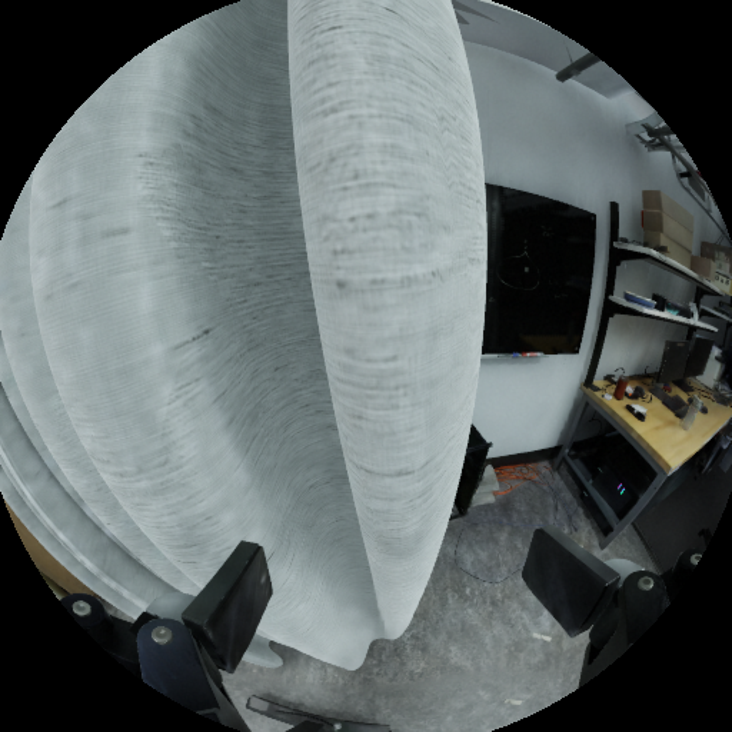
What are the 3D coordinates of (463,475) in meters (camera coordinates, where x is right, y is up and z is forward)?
(0.575, -0.642, 1.401)

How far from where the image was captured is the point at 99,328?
0.188ft

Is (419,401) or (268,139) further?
(268,139)

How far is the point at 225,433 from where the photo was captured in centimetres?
11.5

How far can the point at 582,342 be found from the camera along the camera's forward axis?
4.329ft

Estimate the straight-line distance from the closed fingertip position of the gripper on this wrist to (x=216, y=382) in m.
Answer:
0.11

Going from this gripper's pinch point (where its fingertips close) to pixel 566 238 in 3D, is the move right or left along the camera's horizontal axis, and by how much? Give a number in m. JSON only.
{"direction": "right", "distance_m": 1.084}

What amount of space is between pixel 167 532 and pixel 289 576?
5.07 inches

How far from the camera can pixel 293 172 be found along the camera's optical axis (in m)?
0.13

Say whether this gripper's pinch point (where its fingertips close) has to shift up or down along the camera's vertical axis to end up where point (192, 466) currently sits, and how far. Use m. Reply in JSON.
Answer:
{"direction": "up", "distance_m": 0.019}

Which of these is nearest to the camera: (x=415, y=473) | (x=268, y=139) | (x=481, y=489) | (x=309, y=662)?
(x=415, y=473)

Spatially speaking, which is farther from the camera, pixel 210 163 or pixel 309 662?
pixel 309 662

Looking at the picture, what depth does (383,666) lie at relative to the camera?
0.65m

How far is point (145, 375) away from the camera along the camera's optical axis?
7.4 centimetres

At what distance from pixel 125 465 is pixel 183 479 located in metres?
0.03

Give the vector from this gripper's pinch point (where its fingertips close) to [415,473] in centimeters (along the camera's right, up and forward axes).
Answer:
(0.3, 3.0, 0.2)

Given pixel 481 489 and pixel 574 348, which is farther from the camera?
pixel 481 489

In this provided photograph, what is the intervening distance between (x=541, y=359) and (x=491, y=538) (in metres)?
1.15

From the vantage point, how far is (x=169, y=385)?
84mm

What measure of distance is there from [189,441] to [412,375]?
97 mm

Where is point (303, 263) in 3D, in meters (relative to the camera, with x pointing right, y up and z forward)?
(-0.039, 0.064, 0.156)

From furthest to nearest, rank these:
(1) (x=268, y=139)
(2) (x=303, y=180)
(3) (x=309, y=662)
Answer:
1. (3) (x=309, y=662)
2. (1) (x=268, y=139)
3. (2) (x=303, y=180)

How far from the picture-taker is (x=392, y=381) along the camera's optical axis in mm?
61

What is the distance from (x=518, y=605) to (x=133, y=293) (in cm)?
175.8

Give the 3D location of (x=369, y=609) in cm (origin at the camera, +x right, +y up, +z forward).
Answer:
(0.9, -61.3, 47.1)

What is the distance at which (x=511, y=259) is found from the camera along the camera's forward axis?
3.656 feet

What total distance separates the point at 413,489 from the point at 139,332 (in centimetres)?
11.0
